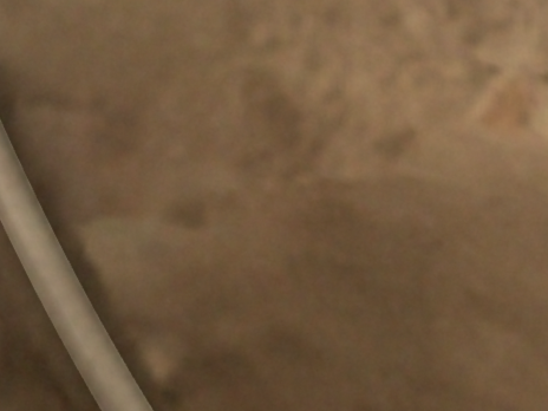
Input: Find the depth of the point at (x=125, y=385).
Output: 145 mm
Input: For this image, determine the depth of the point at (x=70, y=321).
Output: 144 mm
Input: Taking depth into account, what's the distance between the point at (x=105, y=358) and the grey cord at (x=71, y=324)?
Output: 9 mm
